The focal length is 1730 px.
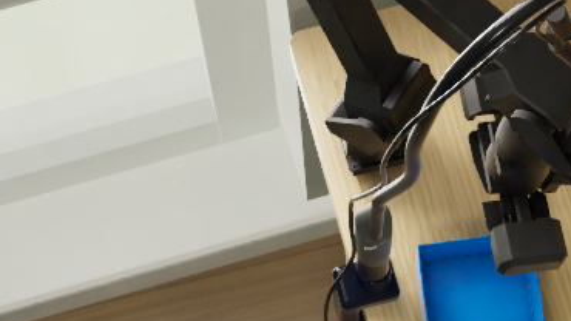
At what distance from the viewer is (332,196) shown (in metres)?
1.702

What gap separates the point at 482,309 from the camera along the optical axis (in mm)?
1645

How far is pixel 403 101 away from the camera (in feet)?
5.080

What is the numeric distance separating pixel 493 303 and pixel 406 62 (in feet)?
0.848

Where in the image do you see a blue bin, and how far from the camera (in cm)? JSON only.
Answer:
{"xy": [459, 306], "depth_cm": 164.7}

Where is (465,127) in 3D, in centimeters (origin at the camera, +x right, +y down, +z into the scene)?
(18.0, -3.3, 172.2)

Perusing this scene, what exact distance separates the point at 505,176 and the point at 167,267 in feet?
3.222

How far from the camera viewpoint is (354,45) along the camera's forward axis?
4.892 ft

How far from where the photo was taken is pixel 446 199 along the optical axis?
169.3 centimetres

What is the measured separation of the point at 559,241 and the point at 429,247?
16.6 centimetres

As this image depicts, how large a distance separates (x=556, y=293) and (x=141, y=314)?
0.918 meters

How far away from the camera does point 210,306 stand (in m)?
2.438

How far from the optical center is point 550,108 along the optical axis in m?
1.354

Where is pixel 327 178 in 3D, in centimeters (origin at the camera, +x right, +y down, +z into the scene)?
(4.2, 1.8, 170.7)

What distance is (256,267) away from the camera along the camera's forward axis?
2.458m
